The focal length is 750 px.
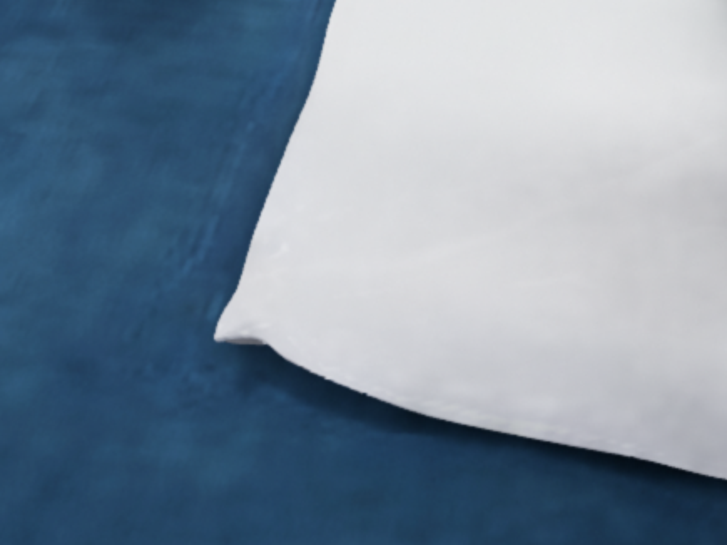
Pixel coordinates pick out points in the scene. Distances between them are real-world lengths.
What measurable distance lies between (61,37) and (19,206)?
0.249 feet

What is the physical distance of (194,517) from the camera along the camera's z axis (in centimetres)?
27.1

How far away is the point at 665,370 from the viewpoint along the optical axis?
0.238 meters

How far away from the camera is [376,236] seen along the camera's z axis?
269 millimetres

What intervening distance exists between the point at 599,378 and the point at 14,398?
0.197 meters

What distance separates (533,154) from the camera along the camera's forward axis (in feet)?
0.863

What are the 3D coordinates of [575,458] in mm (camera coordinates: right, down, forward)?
(72, 61, 250)

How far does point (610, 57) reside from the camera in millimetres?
270

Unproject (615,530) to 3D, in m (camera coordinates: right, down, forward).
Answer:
(0.082, 0.081, 0.242)

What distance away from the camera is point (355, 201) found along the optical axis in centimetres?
27.6

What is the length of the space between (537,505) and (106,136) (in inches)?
8.45

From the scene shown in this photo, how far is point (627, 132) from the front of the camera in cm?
25.7

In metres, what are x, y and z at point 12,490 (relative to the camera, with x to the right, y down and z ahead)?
(-0.106, 0.066, 0.286)

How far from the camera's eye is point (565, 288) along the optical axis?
0.250m

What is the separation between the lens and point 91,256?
12.03 inches

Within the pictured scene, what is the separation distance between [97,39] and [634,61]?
224 millimetres
